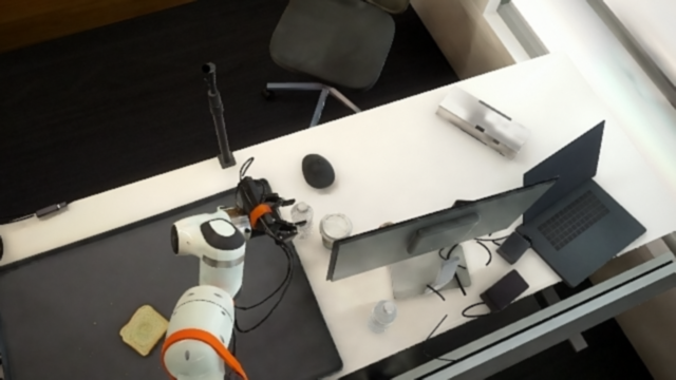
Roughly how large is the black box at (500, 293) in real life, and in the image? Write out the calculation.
True span ≈ 12.7 cm
Opposite edges: (487, 305), (521, 277)
Span in pixels = sqrt((521 - 487)^2 + (305 - 277)^2) = 44 px
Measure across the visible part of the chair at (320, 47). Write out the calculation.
True span ≈ 48.0 cm
Opposite edges: (275, 29), (380, 72)
Span in pixels = sqrt((380 - 275)^2 + (72 - 29)^2) = 113 px
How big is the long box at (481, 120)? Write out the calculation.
True span ≈ 29.7 cm
Opposite edges: (444, 98), (521, 145)
Span in pixels = sqrt((521 - 444)^2 + (145 - 98)^2) = 90 px
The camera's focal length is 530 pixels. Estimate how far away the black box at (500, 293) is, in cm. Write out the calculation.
Distance from the camera = focal length * true span / span in pixels = 530 * 12.7 / 44 = 153.0 cm
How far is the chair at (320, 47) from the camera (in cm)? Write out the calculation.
Distance from the camera = focal length * true span / span in pixels = 530 * 48.0 / 113 = 225.1 cm
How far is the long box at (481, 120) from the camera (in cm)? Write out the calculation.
Distance from the camera = focal length * true span / span in pixels = 530 * 29.7 / 90 = 174.9 cm
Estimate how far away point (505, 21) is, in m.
2.442
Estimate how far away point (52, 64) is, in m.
2.660
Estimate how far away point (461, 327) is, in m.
1.808
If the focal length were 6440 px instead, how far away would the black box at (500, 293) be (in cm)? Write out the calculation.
Distance from the camera = focal length * true span / span in pixels = 6440 * 12.7 / 44 = 1858.8 cm
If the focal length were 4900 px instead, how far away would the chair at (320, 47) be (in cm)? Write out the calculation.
Distance from the camera = focal length * true span / span in pixels = 4900 * 48.0 / 113 = 2081.4 cm
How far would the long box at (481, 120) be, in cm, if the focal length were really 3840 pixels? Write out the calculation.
Distance from the camera = focal length * true span / span in pixels = 3840 * 29.7 / 90 = 1267.2 cm
